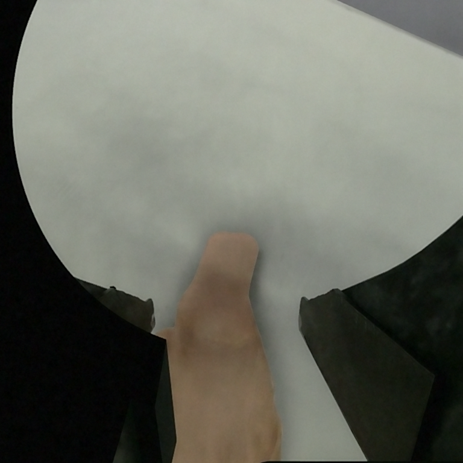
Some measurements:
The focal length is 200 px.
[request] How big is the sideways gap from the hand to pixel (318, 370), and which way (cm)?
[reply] right by 6.1 centimetres
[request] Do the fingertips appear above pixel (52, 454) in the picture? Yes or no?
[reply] yes
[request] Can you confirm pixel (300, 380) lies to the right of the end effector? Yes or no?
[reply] yes
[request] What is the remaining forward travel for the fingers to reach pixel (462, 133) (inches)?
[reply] approximately 4.2 inches
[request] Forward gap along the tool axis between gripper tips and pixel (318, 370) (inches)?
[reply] approximately 0.7 inches
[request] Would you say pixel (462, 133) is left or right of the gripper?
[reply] right
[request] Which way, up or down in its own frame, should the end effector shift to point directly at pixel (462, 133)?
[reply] up
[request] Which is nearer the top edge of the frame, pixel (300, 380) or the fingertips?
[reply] the fingertips
